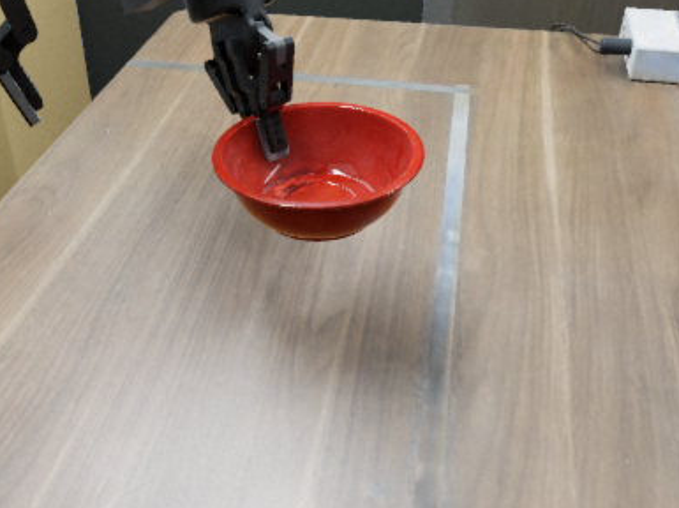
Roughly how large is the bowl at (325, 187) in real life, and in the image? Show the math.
True size ≈ 15.1 cm
Edge pixels: (215, 171), (419, 171)
Size in pixels = 419 - 215 = 204 px
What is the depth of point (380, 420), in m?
0.610
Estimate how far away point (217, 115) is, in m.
1.026
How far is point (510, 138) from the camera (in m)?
0.943
